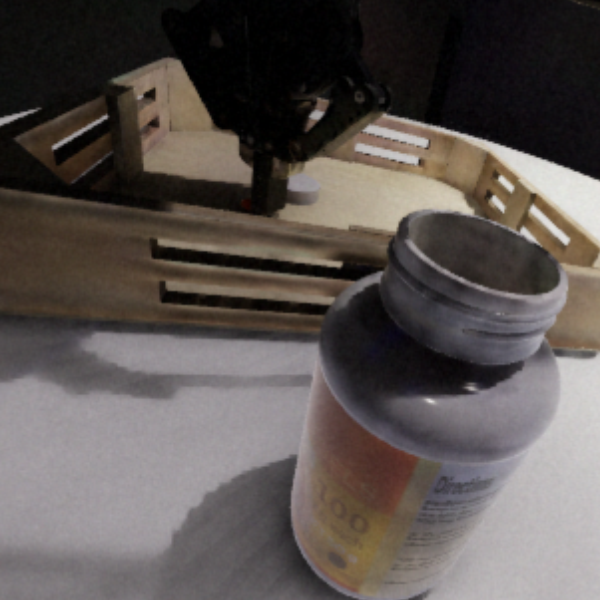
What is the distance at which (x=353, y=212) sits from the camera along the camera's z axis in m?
0.31

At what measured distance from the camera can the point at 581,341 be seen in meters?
0.19

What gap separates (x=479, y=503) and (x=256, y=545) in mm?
69

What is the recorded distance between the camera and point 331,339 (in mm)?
80

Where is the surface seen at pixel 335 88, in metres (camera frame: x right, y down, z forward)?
(0.024, -0.104, 0.200)

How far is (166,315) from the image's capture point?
18.8 centimetres

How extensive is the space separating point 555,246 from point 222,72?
235 mm

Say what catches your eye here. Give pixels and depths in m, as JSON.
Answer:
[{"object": "bottle", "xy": [431, 435], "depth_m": 0.063}]

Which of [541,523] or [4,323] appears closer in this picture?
[541,523]

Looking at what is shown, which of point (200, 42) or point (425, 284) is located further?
point (200, 42)

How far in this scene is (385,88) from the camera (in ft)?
0.67

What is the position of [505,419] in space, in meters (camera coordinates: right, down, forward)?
(0.037, 0.021, 0.062)

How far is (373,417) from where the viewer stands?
0.224 feet

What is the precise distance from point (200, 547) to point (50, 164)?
6.95 inches

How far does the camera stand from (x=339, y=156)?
40.3 centimetres

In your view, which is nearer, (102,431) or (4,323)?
(102,431)

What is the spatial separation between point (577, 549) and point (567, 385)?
86 mm

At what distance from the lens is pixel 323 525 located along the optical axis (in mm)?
96
